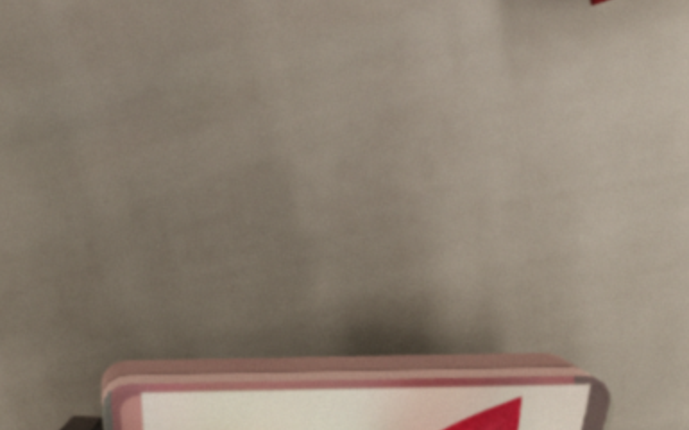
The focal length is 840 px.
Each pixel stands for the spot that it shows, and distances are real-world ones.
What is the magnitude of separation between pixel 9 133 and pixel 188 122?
0.118 ft

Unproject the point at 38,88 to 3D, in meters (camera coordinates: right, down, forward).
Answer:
(-0.060, -0.025, 0.166)

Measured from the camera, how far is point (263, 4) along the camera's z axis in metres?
0.163

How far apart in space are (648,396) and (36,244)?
0.140 meters

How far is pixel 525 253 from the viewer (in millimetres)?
181

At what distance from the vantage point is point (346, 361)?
5.55 inches

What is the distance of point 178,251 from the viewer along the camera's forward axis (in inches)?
6.99

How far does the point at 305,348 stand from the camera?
18.6 centimetres

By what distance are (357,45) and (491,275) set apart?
0.184 feet

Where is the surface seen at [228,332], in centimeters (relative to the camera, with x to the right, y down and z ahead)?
(-2.6, 2.6, 18.4)

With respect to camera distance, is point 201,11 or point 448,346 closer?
point 201,11

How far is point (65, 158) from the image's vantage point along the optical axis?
0.170 m

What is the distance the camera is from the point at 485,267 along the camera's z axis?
0.595ft

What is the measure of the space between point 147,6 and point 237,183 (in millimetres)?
38

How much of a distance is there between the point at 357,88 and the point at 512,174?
37 millimetres

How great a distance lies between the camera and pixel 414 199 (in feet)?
0.577

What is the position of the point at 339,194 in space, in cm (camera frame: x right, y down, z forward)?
(-0.1, -0.4, 17.5)

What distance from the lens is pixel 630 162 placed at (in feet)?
0.575

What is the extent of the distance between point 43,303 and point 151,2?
6.8cm
